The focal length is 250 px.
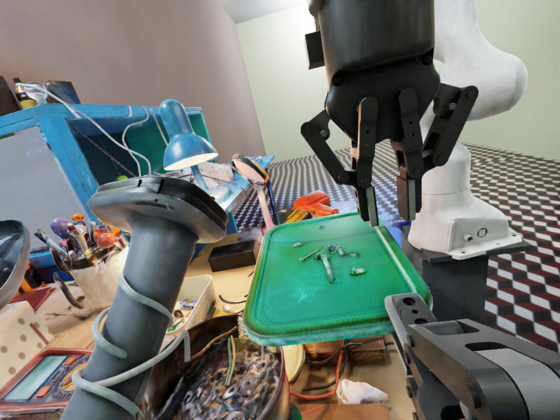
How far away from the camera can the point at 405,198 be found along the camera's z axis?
0.699 feet

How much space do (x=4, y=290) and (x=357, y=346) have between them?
499 millimetres

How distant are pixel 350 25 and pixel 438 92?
0.086 metres

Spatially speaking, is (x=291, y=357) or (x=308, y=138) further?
(x=291, y=357)

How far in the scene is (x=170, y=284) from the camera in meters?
0.261

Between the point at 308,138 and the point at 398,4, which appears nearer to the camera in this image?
the point at 398,4

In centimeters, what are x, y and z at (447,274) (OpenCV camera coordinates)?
(39.2, 15.2, 58.6)

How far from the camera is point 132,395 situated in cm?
22.0

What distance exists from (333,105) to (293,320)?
16.0 centimetres

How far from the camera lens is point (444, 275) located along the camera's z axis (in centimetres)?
58.7

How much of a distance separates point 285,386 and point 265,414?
40 mm

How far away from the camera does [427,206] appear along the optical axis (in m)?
0.565

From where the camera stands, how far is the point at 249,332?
6.56 inches

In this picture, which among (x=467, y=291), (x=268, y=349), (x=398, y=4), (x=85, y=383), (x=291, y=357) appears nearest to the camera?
(x=398, y=4)

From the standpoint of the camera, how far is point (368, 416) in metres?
0.290

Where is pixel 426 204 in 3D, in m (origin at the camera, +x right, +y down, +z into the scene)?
(0.332, -0.012, 0.565)

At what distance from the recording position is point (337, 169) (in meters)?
0.204
